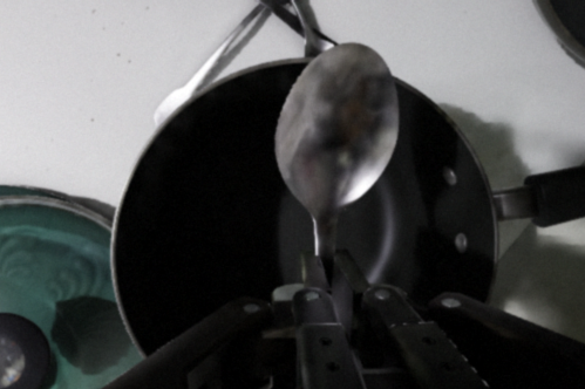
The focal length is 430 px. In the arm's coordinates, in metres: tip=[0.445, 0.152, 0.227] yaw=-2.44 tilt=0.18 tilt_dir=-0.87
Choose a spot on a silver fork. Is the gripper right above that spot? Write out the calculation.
Silver fork: pixel (174, 97)
Spot straight below the gripper: (285, 220)
Gap right in the picture ≈ -0.078 m
Gap up in the picture ≈ 0.088 m
Picture right, in the arm's axes = (cos(yaw), sin(yaw)) = (cos(-2.44), sin(-2.44)) = (-0.764, -0.645)
Picture up, in the arm's axes = (-sin(yaw), cos(yaw)) = (0.645, -0.764)
Move = gap right × picture right + gap up × picture up = -0.078 × (-0.764, -0.645) + 0.088 × (0.645, -0.764) = (0.116, -0.017) m
Target = tip + move = (0.445, 0.152) + (0.116, -0.017) = (0.561, 0.135) m
Length of the move = √(0.116² + (-0.017)²) = 0.117 m
Lined up (within 0.02 m)? 0.117 ≥ 0.02, so no
